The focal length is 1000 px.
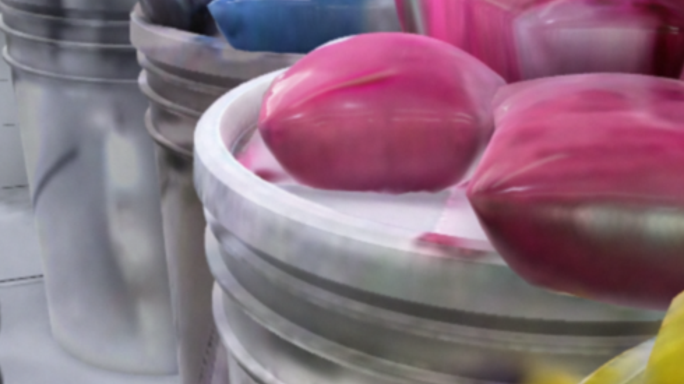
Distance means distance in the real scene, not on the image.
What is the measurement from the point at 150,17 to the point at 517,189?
16.40 inches

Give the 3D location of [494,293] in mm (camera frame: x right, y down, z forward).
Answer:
(49, 32, 319)

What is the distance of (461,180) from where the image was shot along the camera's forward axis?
39.4 cm

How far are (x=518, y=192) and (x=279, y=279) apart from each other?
0.368ft

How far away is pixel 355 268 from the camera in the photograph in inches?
13.26

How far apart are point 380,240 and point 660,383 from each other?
0.15 metres

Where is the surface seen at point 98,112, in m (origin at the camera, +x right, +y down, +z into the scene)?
(-0.206, -0.068, 0.849)

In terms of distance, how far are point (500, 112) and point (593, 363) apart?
0.10 meters

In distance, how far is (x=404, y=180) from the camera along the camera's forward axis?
0.39 m

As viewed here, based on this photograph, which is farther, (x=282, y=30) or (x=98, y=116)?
(x=98, y=116)

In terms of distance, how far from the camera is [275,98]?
38.8 centimetres

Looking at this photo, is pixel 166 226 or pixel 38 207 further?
pixel 38 207

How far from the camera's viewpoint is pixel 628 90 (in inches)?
13.18

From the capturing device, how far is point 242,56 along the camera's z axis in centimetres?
59.8

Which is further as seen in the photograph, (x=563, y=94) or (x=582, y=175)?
(x=563, y=94)

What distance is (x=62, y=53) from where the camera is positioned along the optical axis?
0.84 meters

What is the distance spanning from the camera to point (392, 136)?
373mm
